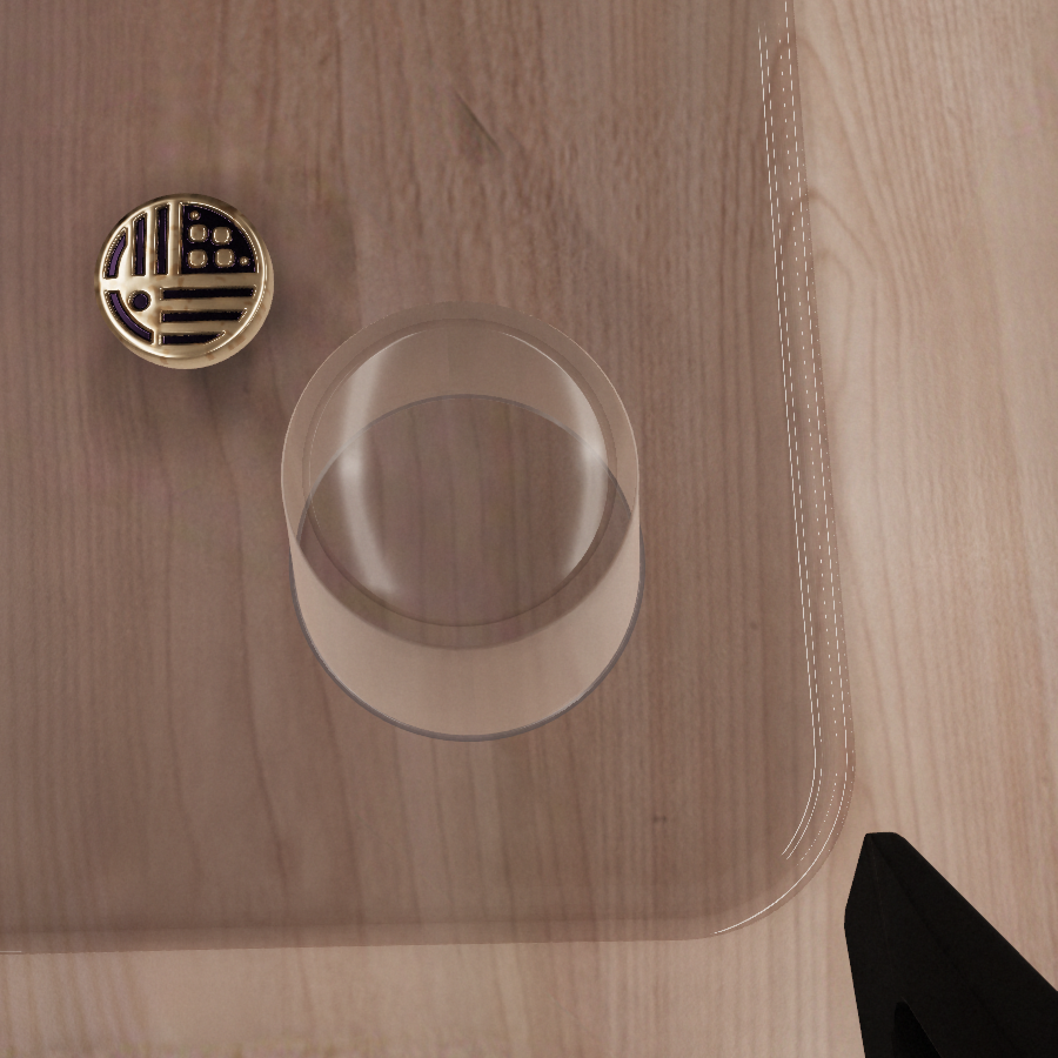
Prompt: Across, is the clear cup bigger than 3 cm?
Response: Yes

Prompt: The clear cup is how far from the camera (centimeters)?
Response: 16.9

